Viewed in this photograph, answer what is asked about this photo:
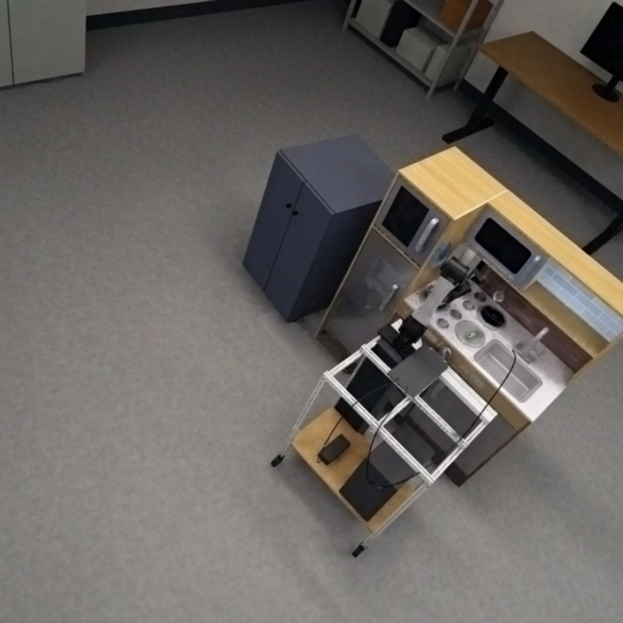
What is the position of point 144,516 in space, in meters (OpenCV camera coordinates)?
(-0.623, 0.766, 2.334)

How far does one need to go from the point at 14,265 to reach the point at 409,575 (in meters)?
2.193

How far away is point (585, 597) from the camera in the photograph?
8.714 ft

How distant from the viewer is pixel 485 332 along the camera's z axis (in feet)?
8.506

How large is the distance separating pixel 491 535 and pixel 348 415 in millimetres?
826

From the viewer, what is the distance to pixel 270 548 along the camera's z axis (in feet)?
7.859

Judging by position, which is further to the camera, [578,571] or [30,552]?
[578,571]

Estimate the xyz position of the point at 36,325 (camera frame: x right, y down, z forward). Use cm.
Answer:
(-119.2, 6.1, 270.2)

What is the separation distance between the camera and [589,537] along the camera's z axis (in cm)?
285.1

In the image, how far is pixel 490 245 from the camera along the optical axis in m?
2.463

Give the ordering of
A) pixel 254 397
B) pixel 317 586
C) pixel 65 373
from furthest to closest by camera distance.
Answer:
pixel 254 397 > pixel 65 373 > pixel 317 586

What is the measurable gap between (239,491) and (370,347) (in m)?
0.804

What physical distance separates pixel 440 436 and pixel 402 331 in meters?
0.715

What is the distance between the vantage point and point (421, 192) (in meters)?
2.306

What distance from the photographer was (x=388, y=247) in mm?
2531

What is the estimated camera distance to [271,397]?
282.2 cm

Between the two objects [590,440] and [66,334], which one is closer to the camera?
[66,334]
